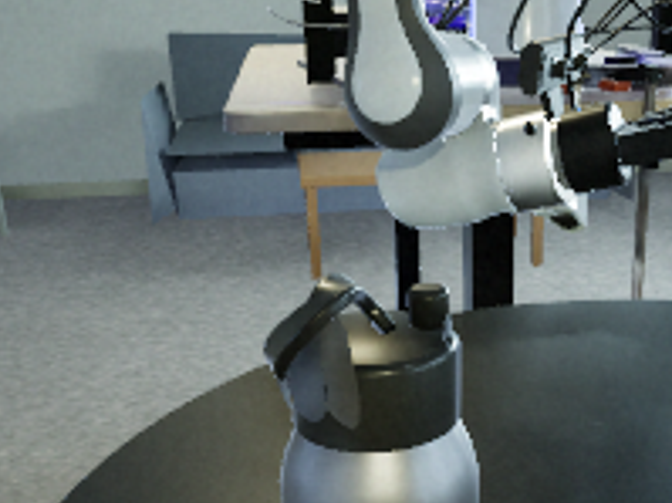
The spot at pixel (650, 403) has a depth from the camera of 85.2cm.
The difference in camera distance, the spot at pixel (562, 25) minus the spot at pixel (268, 460), is 43.2cm.
For the spot at pixel (376, 359) versus the spot at pixel (494, 484), closer to the camera is the spot at pixel (376, 359).
Between the spot at pixel (569, 180) and the spot at pixel (437, 484), the greater distance from the camera belongs to the spot at pixel (569, 180).
The real-world distance between the spot at pixel (569, 180) and the spot at pixel (650, 403) is approximately 22.9cm.
The Euclidean distance from the spot at pixel (494, 484) to the spot at pixel (268, 460) measures 19.6cm.
As the crow flies, the spot at pixel (437, 484) to the spot at pixel (376, 359) is 5.3cm.
